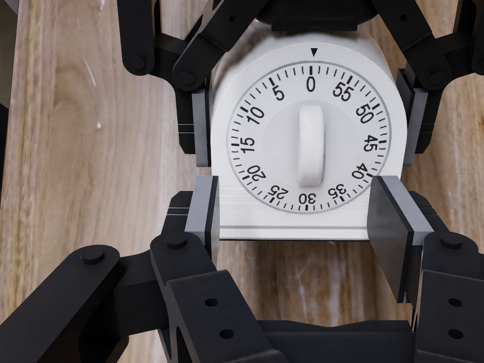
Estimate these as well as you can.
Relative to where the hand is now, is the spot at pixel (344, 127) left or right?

right

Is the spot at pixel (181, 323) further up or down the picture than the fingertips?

down

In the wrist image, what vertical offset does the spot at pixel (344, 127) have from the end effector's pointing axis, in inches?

up: 0.4

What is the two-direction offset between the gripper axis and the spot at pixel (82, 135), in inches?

left: 5.0, down: 2.0

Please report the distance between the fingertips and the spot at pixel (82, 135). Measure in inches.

9.7

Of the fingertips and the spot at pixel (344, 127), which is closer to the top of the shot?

the spot at pixel (344, 127)

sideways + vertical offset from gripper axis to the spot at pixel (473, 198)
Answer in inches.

right: 5.5, down: 3.4

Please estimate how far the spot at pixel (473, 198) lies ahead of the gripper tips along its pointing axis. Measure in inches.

7.0

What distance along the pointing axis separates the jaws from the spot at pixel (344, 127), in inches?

1.8

